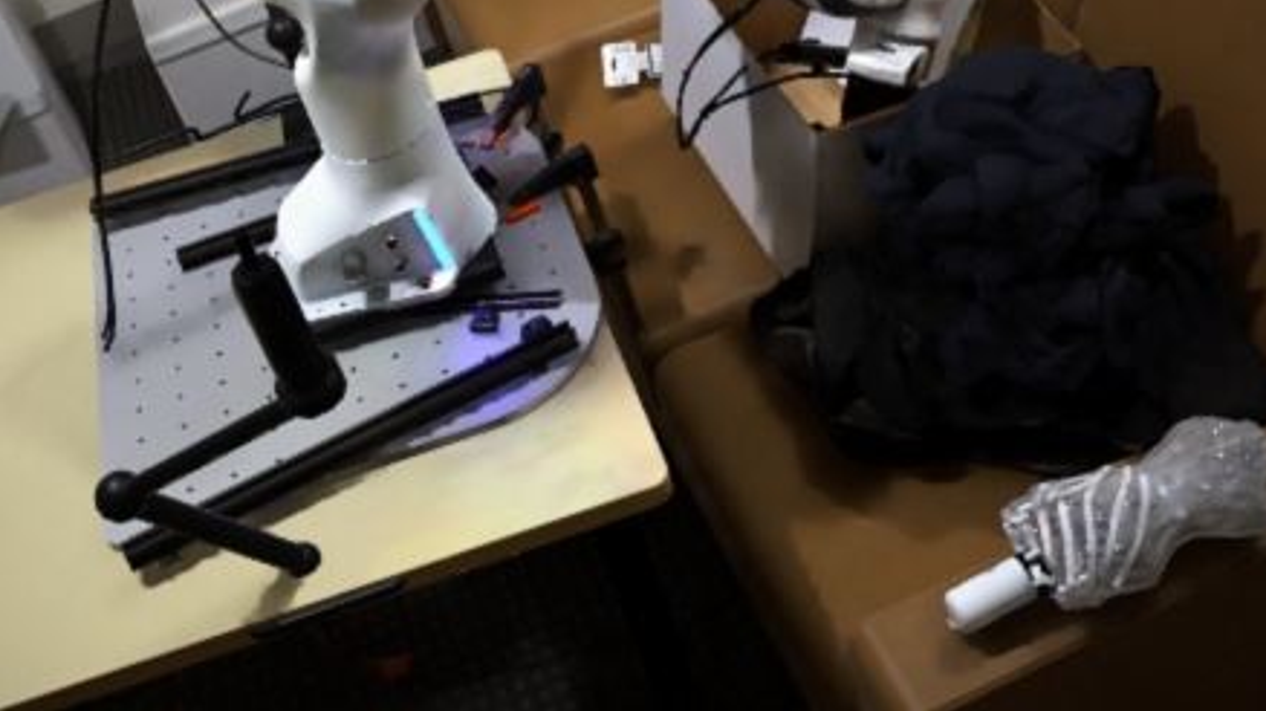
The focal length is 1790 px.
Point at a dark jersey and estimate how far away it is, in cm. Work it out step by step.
Position in the image: (1053, 218)
Opposite edges: (1016, 383), (1058, 54)
Apparent size = sqrt((1058 - 1016)^2 + (383 - 54)^2) = 332 px
Actual size: about 30.6 cm
Distance = focal length * actual size / apparent size = 1790 * 30.6 / 332 = 165.0 cm
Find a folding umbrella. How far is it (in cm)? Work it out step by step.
Position in the image: (1218, 498)
Opposite edges: (1085, 474), (1135, 591)
Apparent size = sqrt((1135 - 1085)^2 + (591 - 474)^2) = 127 px
Actual size: about 9.0 cm
Distance = focal length * actual size / apparent size = 1790 * 9.0 / 127 = 126.9 cm
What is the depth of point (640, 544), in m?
1.729
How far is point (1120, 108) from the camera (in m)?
1.613
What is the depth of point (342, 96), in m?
1.521
